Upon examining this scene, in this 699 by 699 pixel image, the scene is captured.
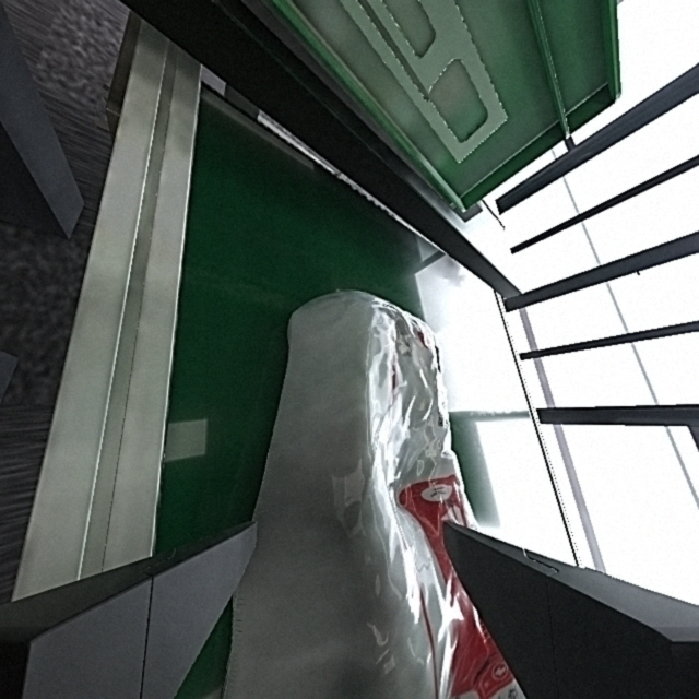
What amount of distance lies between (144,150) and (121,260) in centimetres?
10.0

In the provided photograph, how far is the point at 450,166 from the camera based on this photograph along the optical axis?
0.635 feet

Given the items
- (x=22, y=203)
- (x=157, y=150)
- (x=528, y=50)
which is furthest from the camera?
(x=22, y=203)

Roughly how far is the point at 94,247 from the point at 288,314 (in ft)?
0.430

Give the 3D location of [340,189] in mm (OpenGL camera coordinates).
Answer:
(-14, 243, -325)

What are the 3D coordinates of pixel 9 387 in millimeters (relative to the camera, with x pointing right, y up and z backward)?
(-815, -90, -514)

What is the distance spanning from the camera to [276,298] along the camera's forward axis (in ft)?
0.693

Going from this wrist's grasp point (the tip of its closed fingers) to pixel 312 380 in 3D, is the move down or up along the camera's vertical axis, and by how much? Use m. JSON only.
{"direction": "up", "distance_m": 0.061}

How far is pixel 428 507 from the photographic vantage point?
0.173m

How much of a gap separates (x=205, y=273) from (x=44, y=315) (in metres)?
0.801

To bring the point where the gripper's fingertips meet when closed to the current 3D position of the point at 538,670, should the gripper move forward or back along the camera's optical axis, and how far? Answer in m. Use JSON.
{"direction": "back", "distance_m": 0.046}

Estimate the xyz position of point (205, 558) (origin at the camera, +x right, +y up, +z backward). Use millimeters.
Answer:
(-45, -66, -67)

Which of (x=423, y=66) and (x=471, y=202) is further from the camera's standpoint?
(x=471, y=202)

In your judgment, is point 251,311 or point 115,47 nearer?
point 251,311

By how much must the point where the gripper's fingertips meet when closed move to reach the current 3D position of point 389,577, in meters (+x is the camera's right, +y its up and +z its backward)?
(0.020, -0.033, -0.011)

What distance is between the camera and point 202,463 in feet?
0.475

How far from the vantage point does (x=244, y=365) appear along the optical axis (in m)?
0.177

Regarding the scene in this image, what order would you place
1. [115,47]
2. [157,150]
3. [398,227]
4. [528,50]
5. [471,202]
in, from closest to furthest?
[528,50]
[157,150]
[471,202]
[398,227]
[115,47]

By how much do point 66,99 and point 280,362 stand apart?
4.290ft

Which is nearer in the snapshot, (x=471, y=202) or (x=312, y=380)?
(x=312, y=380)

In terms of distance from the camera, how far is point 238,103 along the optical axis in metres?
0.275

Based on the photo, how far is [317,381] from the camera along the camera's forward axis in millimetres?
151

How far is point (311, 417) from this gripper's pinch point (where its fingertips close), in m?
0.062

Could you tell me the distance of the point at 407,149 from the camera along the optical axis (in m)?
0.169

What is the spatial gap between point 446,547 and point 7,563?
36.95 inches

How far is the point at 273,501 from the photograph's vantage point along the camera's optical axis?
0.421 ft

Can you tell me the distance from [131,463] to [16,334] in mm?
831
